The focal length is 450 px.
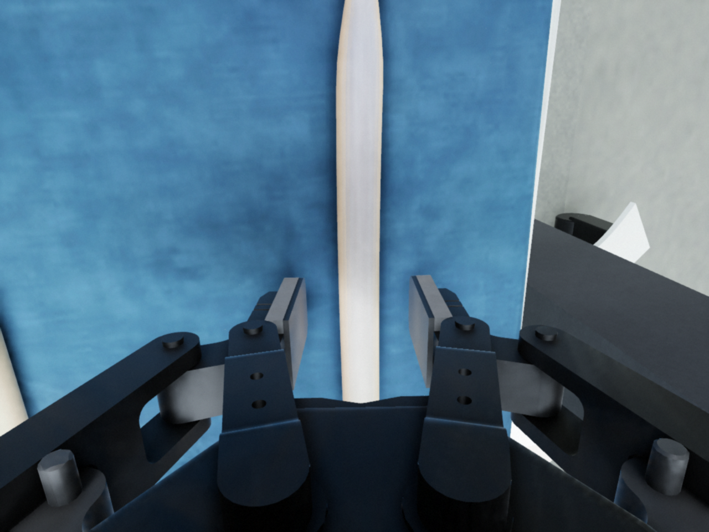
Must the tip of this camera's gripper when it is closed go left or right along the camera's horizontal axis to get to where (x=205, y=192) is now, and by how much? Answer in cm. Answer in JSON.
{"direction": "left", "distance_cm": 5.1}

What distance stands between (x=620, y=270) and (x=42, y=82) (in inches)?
20.33

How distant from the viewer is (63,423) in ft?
0.267

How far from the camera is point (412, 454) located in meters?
0.074

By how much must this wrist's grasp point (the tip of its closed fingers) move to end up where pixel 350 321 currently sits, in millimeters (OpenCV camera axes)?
(-3, 5, 8)

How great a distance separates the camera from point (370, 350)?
16.7cm

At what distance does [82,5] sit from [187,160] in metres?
0.049

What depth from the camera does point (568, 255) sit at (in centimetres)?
53.0

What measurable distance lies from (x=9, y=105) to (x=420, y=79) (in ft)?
0.411

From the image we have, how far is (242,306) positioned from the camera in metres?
0.167

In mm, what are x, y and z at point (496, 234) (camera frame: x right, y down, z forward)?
(55, -12, 175)

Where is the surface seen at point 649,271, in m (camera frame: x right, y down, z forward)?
(0.311, 0.006, 0.476)

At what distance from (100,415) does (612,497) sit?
0.099 meters

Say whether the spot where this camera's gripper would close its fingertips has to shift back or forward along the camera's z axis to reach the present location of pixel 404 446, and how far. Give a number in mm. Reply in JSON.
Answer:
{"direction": "back", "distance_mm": 80}

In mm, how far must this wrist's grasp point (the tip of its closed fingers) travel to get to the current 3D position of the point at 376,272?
15

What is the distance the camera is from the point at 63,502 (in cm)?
7.3

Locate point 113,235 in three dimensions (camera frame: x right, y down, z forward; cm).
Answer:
(-8.0, -1.0, 15.0)

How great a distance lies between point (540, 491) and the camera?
0.217 feet

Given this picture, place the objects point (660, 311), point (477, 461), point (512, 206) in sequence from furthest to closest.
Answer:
1. point (660, 311)
2. point (512, 206)
3. point (477, 461)

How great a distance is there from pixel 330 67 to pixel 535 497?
0.130 m

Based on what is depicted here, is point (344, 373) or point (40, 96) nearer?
point (40, 96)

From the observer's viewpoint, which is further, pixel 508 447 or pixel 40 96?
pixel 40 96

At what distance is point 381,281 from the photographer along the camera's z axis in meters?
0.173

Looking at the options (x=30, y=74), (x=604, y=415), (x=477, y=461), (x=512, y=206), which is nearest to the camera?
(x=477, y=461)

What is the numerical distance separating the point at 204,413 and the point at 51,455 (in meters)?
0.040

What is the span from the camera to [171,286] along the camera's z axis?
0.159 metres
